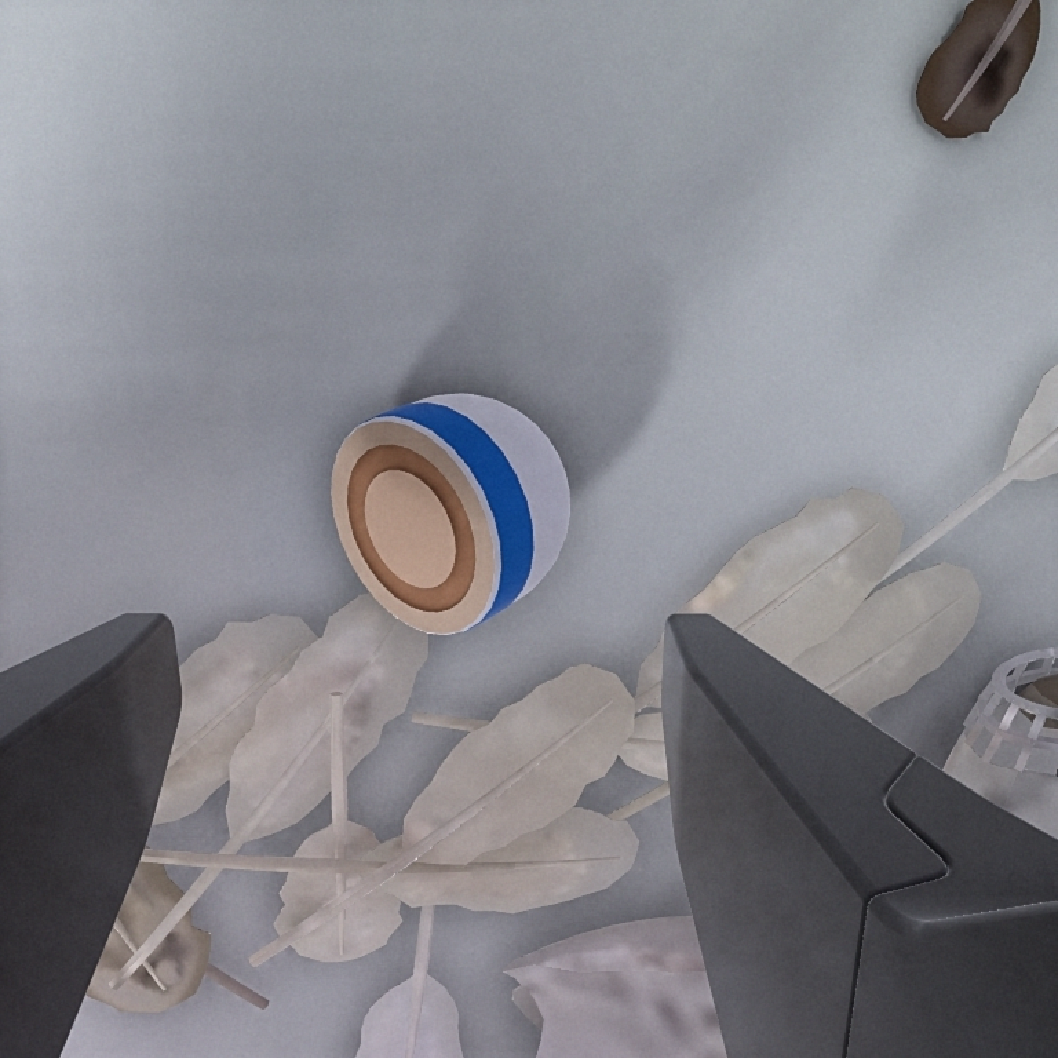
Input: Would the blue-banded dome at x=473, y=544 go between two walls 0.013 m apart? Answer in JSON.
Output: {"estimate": false}
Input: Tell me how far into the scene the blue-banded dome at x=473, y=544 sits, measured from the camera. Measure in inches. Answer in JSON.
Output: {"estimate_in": 5.2}
